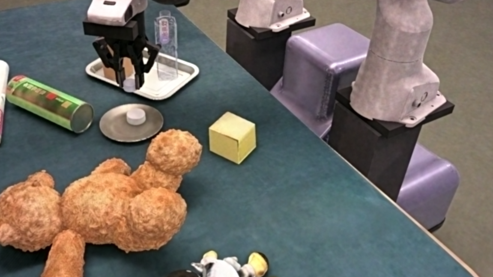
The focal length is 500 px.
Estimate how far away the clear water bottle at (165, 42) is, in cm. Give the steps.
Real span ~ 16.8 cm
Opposite edges: (164, 9), (168, 80)
Span in the image = sqrt((168 - 164)**2 + (80 - 9)**2) = 71 px
Depth = focal length * real span / span in the image = 500 * 16.8 / 71 = 118.3 cm
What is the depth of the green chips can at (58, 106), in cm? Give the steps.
Real span ~ 20.4 cm
Opposite edges: (8, 83), (91, 122)
Span in the image = sqrt((91 - 8)**2 + (122 - 83)**2) = 92 px
Depth = focal length * real span / span in the image = 500 * 20.4 / 92 = 110.9 cm
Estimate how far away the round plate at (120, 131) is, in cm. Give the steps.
Real span ~ 13.3 cm
Opposite edges: (99, 122), (163, 122)
Span in the image = 163 - 99 = 64 px
Depth = focal length * real span / span in the image = 500 * 13.3 / 64 = 103.9 cm
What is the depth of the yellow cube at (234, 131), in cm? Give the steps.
Real span ~ 8.5 cm
Opposite edges: (223, 156), (241, 118)
Span in the image = sqrt((241 - 223)**2 + (156 - 118)**2) = 42 px
Depth = focal length * real span / span in the image = 500 * 8.5 / 42 = 101.2 cm
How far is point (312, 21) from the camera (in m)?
1.461
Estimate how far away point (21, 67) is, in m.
1.240
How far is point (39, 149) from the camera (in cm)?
98.9
